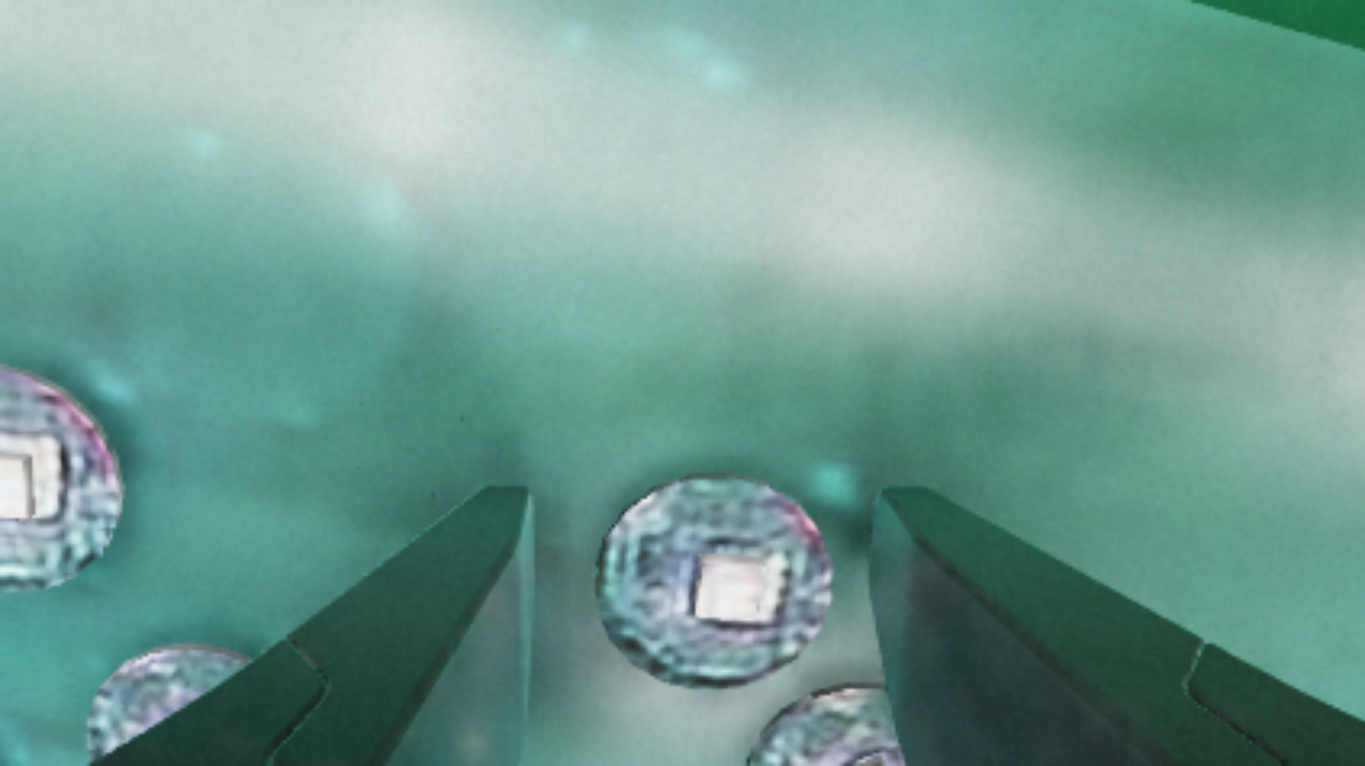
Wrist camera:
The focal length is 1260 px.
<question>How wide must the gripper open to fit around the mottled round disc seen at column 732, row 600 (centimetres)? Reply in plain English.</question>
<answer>2 centimetres or so.</answer>
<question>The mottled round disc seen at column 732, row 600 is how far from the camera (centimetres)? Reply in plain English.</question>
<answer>Somewhere near 11 centimetres.</answer>
